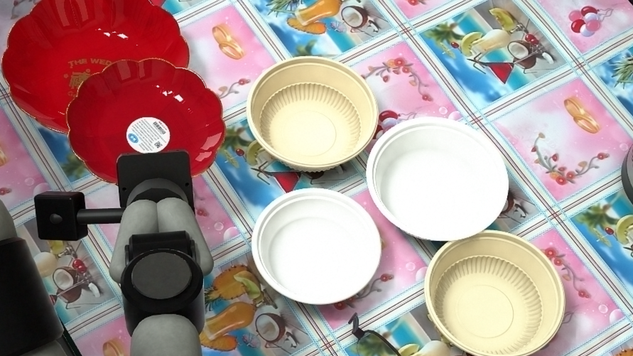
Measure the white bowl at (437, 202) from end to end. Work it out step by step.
Actual size ≈ 15.3 cm
Opposite edges: (366, 179), (507, 179)
Size in pixels = 507 − 366 = 141 px
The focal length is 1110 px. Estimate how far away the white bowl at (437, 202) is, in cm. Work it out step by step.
Distance from the camera = focal length × actual size ÷ size in pixels = 1110 × 15.3 ÷ 141 = 120.4 cm
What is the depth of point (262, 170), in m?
1.241
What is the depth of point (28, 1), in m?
1.320
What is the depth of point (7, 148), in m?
1.222
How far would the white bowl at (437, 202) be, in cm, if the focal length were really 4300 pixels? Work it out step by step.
Distance from the camera = focal length × actual size ÷ size in pixels = 4300 × 15.3 ÷ 141 = 466.6 cm
